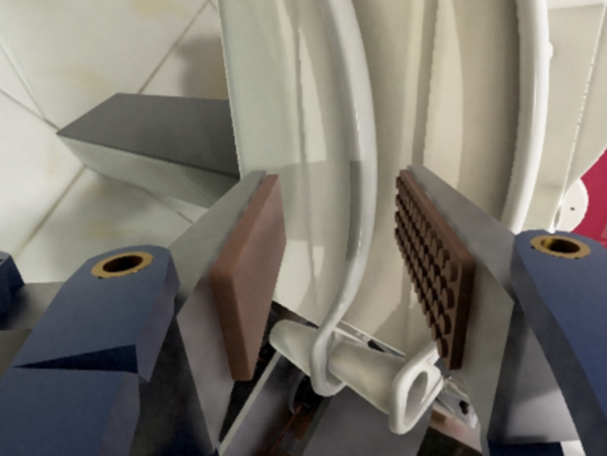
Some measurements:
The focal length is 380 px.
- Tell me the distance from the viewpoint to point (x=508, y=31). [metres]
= 0.100
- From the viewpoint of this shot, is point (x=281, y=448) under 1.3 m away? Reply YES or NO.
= YES
